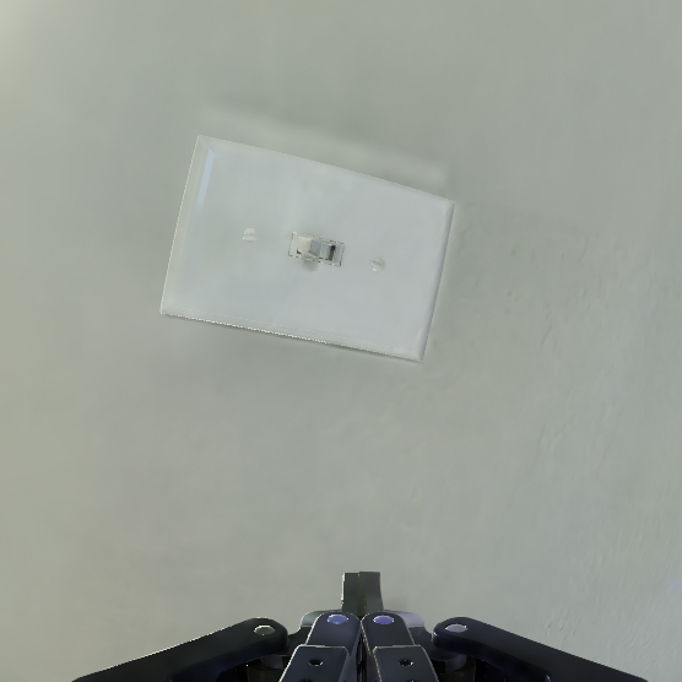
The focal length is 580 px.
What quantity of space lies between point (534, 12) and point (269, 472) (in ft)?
0.952

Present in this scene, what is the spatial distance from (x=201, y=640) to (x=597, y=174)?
0.307 meters

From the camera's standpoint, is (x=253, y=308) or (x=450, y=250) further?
(x=450, y=250)

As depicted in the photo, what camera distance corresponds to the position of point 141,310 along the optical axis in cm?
24.8

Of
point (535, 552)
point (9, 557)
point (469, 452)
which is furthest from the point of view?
point (535, 552)

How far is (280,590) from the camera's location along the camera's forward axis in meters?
0.278

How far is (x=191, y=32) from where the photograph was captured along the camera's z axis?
239 mm

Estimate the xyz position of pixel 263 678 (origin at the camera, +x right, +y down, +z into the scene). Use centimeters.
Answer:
(-2.0, 8.3, 12.5)

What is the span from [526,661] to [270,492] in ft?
0.590

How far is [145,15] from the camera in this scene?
232 millimetres

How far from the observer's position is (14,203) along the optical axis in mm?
227

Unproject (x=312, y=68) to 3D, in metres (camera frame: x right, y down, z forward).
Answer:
(-0.015, -0.131, 0.256)

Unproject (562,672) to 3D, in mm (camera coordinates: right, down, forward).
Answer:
(48, 70, 103)

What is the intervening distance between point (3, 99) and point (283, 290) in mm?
162

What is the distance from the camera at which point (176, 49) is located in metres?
0.238

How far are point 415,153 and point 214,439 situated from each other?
168 mm

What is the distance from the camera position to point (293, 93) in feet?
0.836

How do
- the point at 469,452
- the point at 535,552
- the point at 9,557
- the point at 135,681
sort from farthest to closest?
the point at 535,552, the point at 469,452, the point at 9,557, the point at 135,681

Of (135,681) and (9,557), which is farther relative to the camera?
(9,557)

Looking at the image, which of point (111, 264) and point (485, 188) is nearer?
point (111, 264)

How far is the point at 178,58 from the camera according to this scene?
239 mm

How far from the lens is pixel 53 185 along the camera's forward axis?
231 millimetres

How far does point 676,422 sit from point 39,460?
1.250 feet
